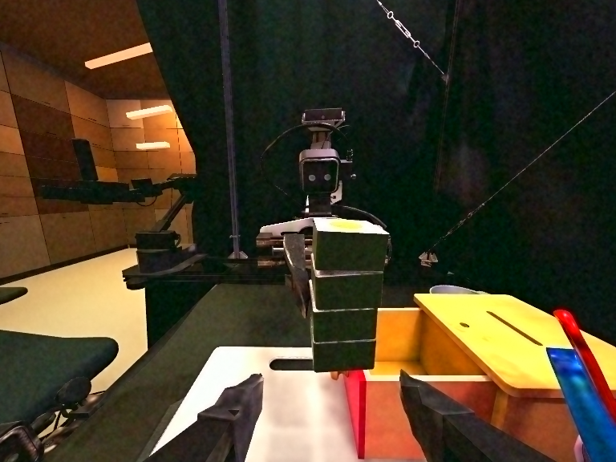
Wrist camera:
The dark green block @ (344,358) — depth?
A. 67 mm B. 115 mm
B
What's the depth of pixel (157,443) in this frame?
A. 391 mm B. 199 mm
B
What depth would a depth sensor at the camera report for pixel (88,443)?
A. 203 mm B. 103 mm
A
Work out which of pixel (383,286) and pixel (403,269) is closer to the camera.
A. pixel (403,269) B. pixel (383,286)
B
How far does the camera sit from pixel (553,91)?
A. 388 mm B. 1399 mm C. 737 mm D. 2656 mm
A
